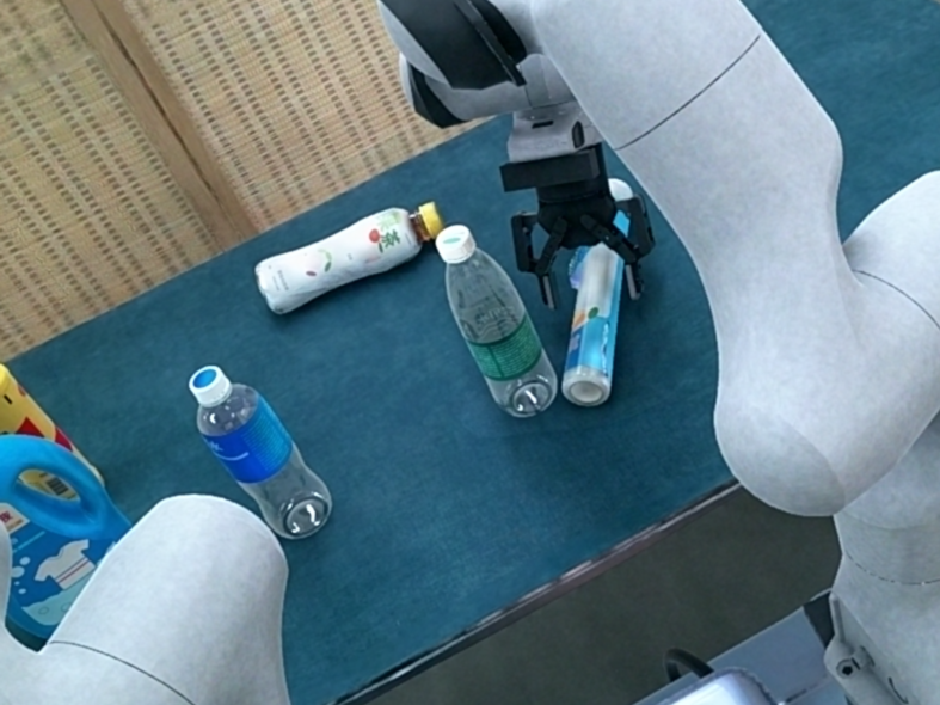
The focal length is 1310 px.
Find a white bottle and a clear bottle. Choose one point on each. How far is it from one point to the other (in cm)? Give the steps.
White bottle: at (303, 283), depth ~ 149.7 cm
Clear bottle: at (534, 384), depth ~ 128.0 cm
Difference across the image ~ 29.6 cm
Depth difference = 149.7 - 128.0 = 21.7 cm
Total distance = sqrt(difference across the image**2 + depth difference**2) = sqrt(29.6**2 + 21.7**2) = 36.7 cm
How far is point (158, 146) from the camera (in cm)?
179.9
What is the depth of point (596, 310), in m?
1.331
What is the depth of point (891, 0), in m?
1.639
